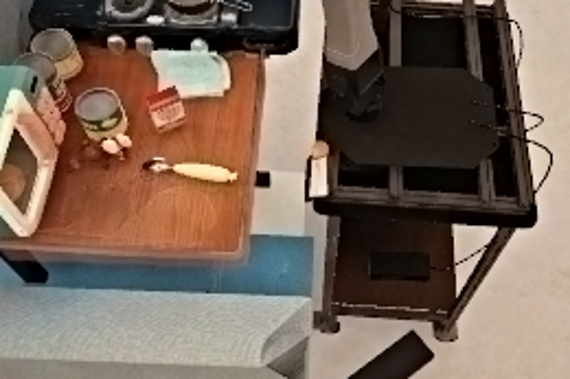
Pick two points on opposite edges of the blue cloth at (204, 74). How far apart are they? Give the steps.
Actual size ≈ 12.0 cm
Edge pixels: (158, 74), (229, 74)
Size in the image = 229 − 158 = 71 px
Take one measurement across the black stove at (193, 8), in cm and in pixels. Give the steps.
Actual size ≈ 46.7 cm
Edge pixels: (33, 4), (299, 12)
Size in the image = √((299 − 33)² + (12 − 4)²) = 266 px
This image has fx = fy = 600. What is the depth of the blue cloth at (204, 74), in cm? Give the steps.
Depth = focal length × actual size / size in the image = 600 × 12.0 / 71 = 101.4 cm
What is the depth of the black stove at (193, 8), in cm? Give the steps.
Depth = focal length × actual size / size in the image = 600 × 46.7 / 266 = 105.3 cm
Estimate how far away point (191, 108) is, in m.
0.985
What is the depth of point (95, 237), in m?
0.859
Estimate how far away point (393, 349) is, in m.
1.450
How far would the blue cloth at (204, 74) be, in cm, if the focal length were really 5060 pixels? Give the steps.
Depth = focal length × actual size / size in the image = 5060 × 12.0 / 71 = 855.2 cm
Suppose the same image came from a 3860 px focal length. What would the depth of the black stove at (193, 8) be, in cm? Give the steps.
Depth = focal length × actual size / size in the image = 3860 × 46.7 / 266 = 677.7 cm
